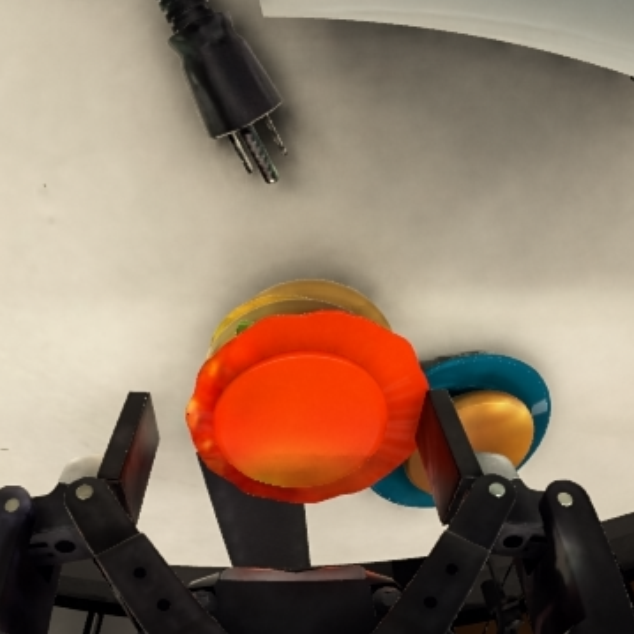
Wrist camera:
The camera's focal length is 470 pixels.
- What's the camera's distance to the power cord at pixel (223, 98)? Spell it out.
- One hundred twenty-one millimetres.
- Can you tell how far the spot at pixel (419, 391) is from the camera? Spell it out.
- One hundred forty-four millimetres.
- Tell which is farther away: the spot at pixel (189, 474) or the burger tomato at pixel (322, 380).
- The spot at pixel (189, 474).
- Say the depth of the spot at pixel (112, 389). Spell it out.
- One hundred ninety-five millimetres.
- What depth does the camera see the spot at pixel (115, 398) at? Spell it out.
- One hundred ninety-eight millimetres.
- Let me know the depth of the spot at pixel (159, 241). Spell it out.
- One hundred sixty-four millimetres.
